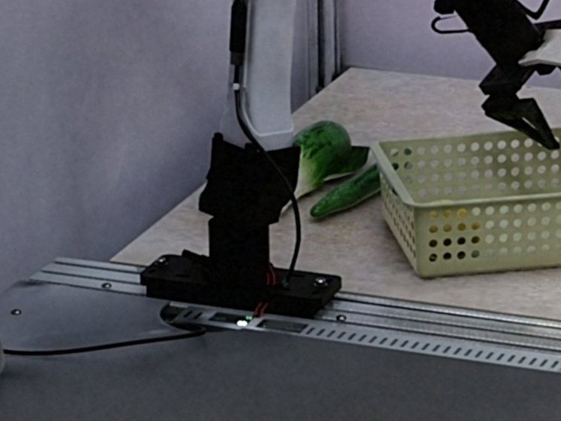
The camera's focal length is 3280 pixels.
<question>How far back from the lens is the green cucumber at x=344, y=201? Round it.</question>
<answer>About 3.6 m</answer>
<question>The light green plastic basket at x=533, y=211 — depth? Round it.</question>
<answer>About 3.4 m</answer>
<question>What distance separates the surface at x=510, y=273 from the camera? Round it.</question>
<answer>About 3.4 m</answer>
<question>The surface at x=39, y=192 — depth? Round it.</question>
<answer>About 3.4 m</answer>
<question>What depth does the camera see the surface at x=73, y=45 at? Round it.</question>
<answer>About 3.5 m</answer>
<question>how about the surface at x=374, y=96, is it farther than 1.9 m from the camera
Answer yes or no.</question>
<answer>Yes</answer>
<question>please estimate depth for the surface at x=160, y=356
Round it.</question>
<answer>About 3.2 m</answer>
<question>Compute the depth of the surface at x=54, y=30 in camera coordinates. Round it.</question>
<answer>About 3.4 m</answer>
